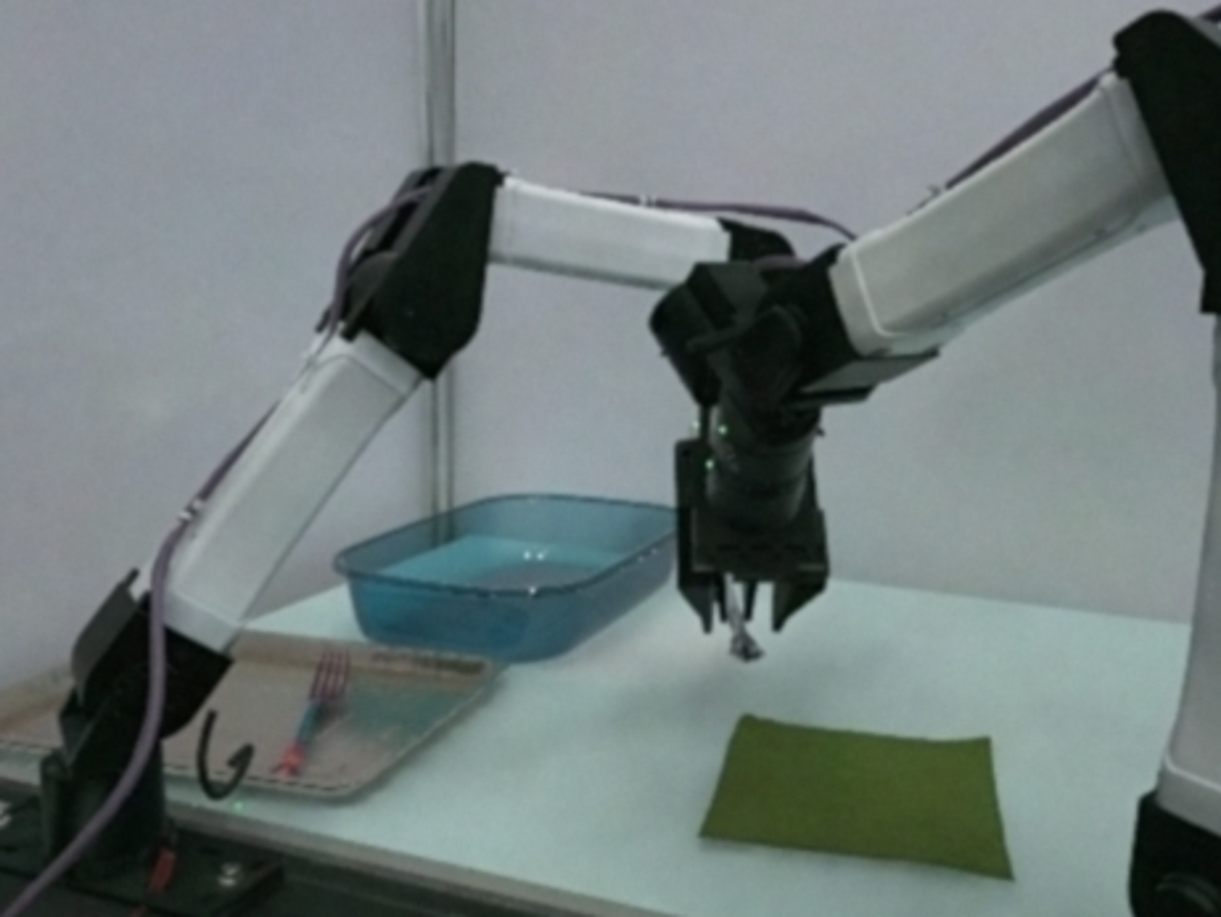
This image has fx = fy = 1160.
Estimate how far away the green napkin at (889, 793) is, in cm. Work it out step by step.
Real size ≈ 19.5 cm
Endpoints: (721, 770), (998, 809)
Size in the image = √((998 - 721)² + (809 - 770)²) = 280 px
Distance from the camera = focal length · real size / size in the image = 1160 · 19.5 / 280 = 80.8 cm
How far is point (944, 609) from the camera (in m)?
1.25
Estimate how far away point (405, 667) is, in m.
1.01
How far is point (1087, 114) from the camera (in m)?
0.46
